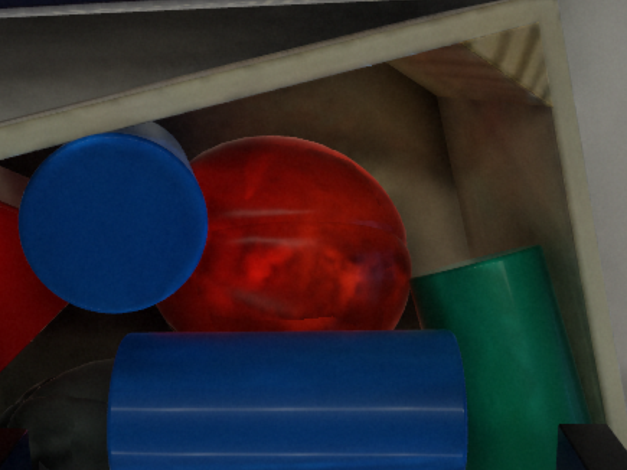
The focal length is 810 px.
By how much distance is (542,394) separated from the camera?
0.152 m

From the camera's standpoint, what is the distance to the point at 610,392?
0.155 meters

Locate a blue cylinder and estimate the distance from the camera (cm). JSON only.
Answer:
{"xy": [165, 391], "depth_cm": 13.5}

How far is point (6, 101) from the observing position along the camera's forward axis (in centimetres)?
18.3

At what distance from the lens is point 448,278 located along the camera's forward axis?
0.155 metres

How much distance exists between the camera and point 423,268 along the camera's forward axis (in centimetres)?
20.6

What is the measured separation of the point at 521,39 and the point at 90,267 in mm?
82

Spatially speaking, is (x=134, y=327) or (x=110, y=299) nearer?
(x=110, y=299)

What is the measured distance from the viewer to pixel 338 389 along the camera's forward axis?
135 millimetres

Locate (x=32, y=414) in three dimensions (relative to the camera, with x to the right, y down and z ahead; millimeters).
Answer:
(-57, 36, 164)

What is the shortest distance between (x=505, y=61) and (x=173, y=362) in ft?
0.252

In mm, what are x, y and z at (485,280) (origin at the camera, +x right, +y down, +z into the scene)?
(33, 9, 153)

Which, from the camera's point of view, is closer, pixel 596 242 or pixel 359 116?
pixel 596 242

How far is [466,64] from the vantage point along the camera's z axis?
0.148 m

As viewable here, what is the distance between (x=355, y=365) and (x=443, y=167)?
0.262 feet

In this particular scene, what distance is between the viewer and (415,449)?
0.134 metres

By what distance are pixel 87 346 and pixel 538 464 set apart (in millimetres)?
106

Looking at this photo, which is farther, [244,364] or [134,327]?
[134,327]
